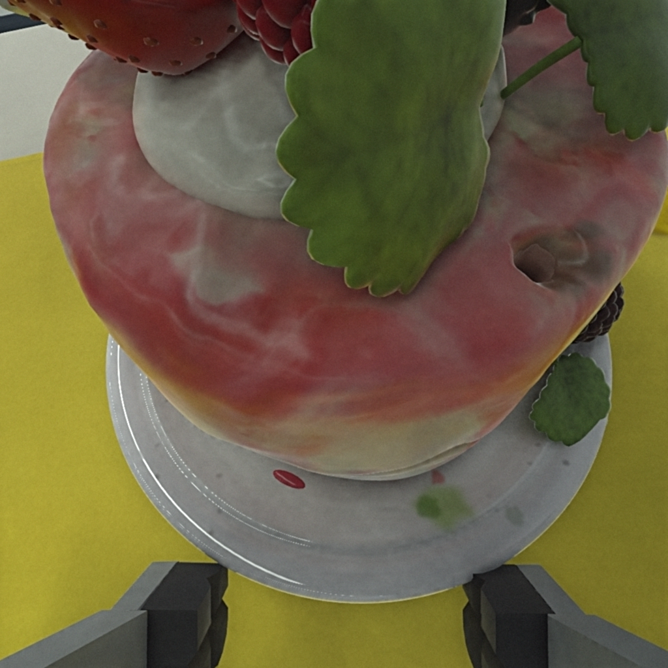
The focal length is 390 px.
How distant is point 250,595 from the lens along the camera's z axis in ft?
0.371

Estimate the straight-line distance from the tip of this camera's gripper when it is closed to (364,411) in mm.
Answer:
64

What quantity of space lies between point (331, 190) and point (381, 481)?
2.89 inches

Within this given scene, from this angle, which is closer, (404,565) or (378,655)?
(404,565)

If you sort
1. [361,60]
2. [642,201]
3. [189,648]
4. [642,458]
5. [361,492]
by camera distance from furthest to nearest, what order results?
[642,458], [361,492], [189,648], [642,201], [361,60]

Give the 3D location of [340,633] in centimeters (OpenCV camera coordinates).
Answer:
(0.2, 8.2, 10.7)

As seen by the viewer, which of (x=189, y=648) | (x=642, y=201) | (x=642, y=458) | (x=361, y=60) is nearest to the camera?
(x=361, y=60)

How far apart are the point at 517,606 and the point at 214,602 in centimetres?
5.4

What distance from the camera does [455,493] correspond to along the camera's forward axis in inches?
3.27

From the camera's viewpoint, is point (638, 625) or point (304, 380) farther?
point (638, 625)

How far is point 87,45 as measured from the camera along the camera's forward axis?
4.0 centimetres

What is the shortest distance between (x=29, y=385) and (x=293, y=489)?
129 millimetres

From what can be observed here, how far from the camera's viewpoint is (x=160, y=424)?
89mm

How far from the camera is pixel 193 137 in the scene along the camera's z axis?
3.9 cm

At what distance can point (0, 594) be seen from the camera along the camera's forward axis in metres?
0.117

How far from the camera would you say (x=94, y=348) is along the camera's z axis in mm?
158

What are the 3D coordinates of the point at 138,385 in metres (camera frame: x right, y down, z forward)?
(-0.046, 0.012, 0.093)

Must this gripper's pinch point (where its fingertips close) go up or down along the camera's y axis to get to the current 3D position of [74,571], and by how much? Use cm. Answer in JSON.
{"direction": "down", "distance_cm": 1.8}

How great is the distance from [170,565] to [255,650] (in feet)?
0.169

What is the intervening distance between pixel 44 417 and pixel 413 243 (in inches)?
6.47

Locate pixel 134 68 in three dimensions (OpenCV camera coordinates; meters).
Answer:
(-0.027, -0.036, 0.053)

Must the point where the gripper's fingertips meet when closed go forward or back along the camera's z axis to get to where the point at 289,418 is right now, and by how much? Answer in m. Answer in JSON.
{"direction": "back", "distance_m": 0.043}

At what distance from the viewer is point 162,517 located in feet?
0.410

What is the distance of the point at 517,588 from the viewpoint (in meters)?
0.070

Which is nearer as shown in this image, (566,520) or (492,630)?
(492,630)

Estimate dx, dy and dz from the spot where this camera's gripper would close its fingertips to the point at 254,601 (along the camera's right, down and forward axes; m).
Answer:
(-0.025, 0.022, 0.030)

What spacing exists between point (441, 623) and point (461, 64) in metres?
0.128
